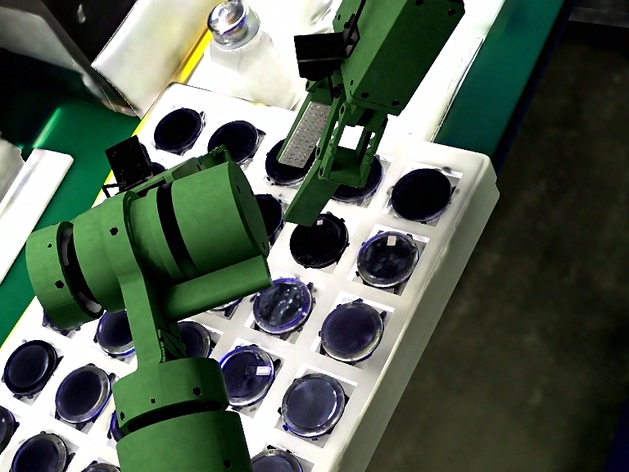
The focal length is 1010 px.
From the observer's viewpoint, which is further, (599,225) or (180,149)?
(599,225)

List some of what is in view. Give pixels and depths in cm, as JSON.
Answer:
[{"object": "black round watch case", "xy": [328, 240], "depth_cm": 83.5}]

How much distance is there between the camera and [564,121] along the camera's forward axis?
1.798 meters

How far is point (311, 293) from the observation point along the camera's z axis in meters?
0.818

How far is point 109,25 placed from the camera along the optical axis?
997mm

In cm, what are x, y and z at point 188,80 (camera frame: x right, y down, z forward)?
(-13.3, -16.4, 107.1)

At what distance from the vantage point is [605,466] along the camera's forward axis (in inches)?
57.69

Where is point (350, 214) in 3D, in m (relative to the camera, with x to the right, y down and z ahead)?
(0.030, -0.018, 0.845)

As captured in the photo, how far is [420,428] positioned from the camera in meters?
1.592

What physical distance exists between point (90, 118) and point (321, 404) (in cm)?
48.7

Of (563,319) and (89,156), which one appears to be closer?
(89,156)

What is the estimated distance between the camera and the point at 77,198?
1.039 meters

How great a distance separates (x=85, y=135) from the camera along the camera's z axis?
1083 mm

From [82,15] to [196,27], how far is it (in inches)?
6.26

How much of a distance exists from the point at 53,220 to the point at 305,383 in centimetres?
38.9

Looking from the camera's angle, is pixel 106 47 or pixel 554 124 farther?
pixel 554 124

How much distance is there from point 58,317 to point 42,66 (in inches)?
24.43

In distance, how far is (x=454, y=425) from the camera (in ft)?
5.170
